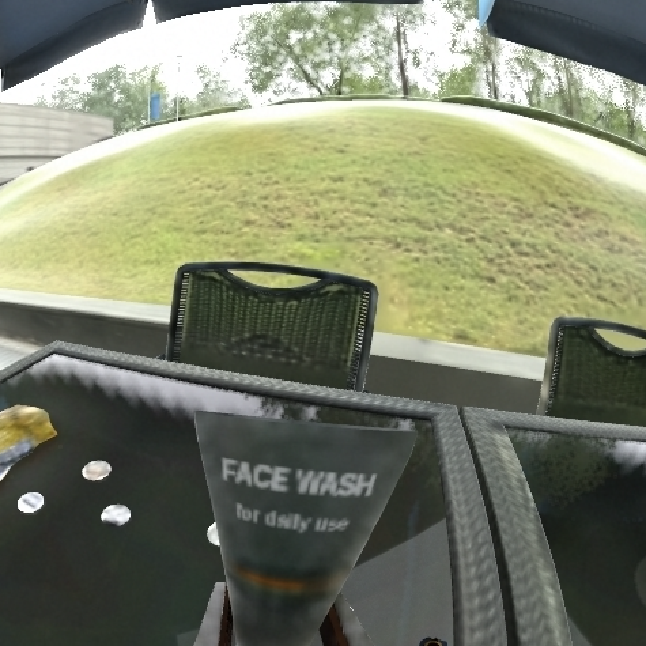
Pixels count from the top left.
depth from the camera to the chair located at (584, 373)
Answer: 688 mm
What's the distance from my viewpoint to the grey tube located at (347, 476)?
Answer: 82 mm
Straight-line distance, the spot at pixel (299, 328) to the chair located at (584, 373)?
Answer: 668 mm
